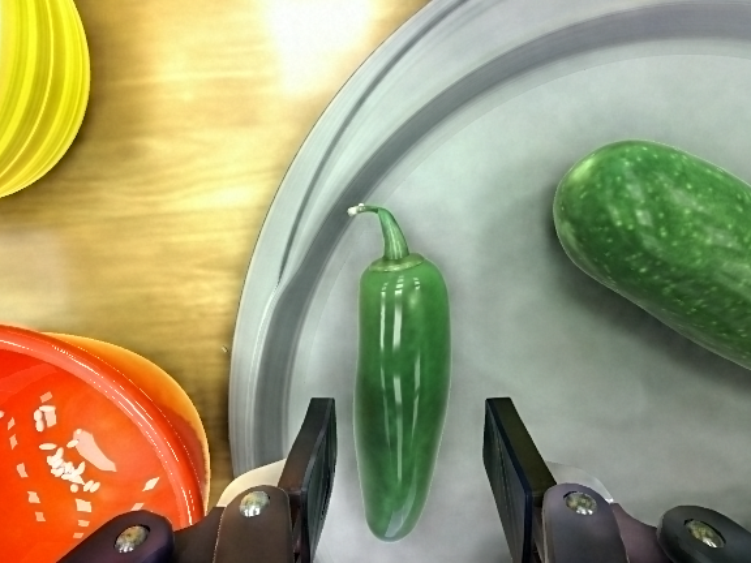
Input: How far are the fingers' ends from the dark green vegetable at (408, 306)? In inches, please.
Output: 1.4 inches
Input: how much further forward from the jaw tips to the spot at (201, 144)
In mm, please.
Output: 42 millimetres
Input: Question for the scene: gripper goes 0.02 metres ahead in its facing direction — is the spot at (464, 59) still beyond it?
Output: Yes
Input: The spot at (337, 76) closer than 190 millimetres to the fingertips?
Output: Yes
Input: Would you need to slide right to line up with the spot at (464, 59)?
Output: Yes
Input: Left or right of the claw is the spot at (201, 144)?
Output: Left
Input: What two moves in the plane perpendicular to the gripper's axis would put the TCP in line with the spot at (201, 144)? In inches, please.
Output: Left 2.9 inches; up 3.4 inches
